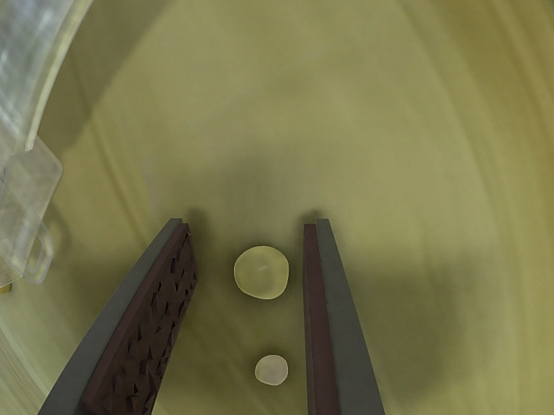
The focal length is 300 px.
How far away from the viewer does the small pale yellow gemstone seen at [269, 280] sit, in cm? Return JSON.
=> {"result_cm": 8.6}
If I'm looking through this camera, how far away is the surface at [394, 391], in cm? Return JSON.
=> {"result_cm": 9.9}
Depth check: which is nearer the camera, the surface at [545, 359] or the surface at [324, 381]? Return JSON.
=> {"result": "surface at [324, 381]"}
